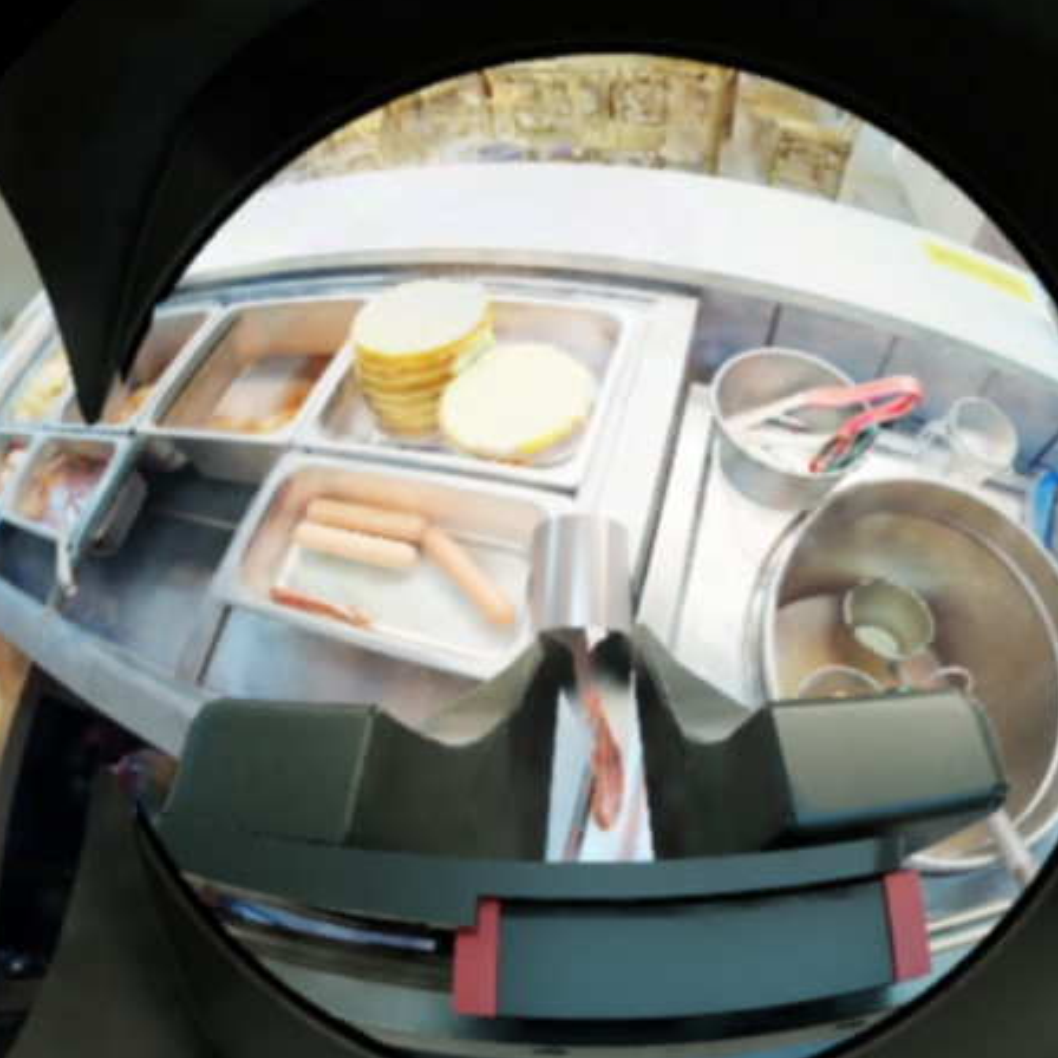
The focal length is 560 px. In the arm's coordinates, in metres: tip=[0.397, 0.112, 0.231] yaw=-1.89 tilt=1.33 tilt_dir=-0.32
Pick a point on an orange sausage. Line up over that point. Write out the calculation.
Orange sausage: at (480, 586)
Spot straight below the gripper: (605, 740)
Gap right in the image ≈ -0.108 m
Gap up in the image ≈ 0.150 m
Image right, in the arm's axes = (cos(yaw), sin(yaw)) = (cos(-1.89), sin(-1.89)) = (-0.314, -0.949)
Image up, in the arm's axes = (-sin(yaw), cos(yaw)) = (0.949, -0.314)
Move = gap right · image right + gap up · image up = -0.108 · (-0.314, -0.949) + 0.150 · (0.949, -0.314) = (0.176, 0.055) m
Target = tip + move = (0.397, 0.112) + (0.176, 0.055) = (0.573, 0.167) m
Length of the move = √(0.176² + 0.055²) = 0.184 m
Lined up already (within 0.02 m)? 0.184 ≥ 0.02, so no
